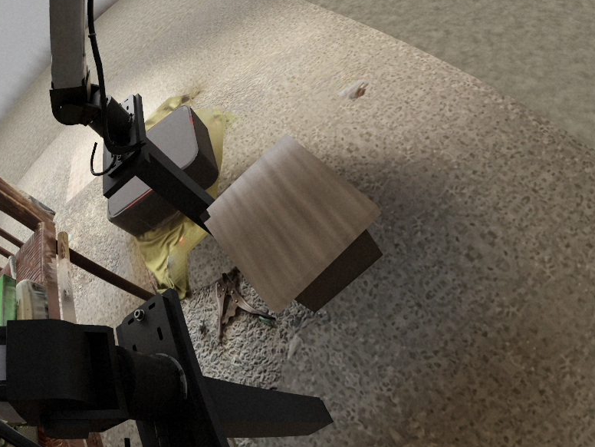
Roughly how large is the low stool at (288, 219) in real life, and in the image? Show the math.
Real size ~ 28.3 cm
Endpoints: (245, 172), (348, 284)
Size in the image = sqrt((348 - 245)**2 + (284 - 172)**2) = 152 px
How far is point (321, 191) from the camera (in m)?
0.622
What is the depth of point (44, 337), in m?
0.210
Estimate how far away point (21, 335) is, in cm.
20.1
